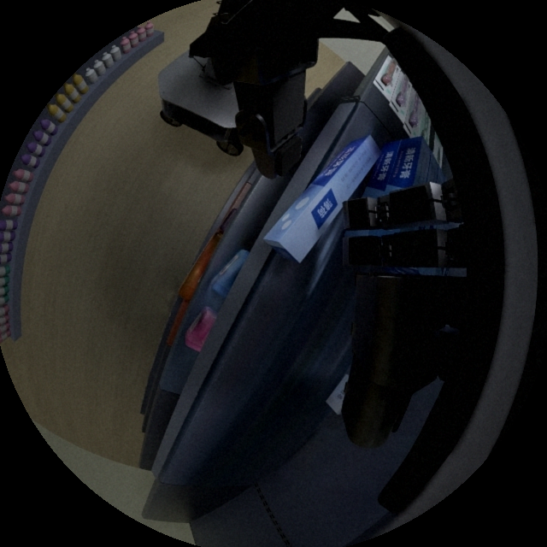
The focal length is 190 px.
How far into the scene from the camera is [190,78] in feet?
1.61

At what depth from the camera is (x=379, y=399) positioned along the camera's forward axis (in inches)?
1.42

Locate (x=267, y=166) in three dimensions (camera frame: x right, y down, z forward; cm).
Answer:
(-0.4, -6.4, 10.4)

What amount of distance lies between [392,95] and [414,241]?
40.2 cm

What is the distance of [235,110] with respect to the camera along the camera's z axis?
618mm

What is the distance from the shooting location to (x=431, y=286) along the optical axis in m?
0.03

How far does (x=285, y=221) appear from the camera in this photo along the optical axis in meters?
0.18

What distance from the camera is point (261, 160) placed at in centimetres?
10.2

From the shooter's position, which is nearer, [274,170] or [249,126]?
[249,126]

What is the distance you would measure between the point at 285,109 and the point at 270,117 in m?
0.01

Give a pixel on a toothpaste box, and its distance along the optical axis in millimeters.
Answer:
(375, 185), 221 millimeters

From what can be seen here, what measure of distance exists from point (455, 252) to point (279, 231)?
14.4cm

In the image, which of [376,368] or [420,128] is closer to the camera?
[376,368]

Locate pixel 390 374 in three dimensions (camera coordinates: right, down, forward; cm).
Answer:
(2.3, 2.0, 3.1)

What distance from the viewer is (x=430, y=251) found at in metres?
0.09

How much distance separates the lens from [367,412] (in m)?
0.04

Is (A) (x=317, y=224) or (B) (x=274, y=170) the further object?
(A) (x=317, y=224)

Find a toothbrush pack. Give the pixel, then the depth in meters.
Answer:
[413,121], 0.245 meters

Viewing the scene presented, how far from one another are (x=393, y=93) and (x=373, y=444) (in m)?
0.52
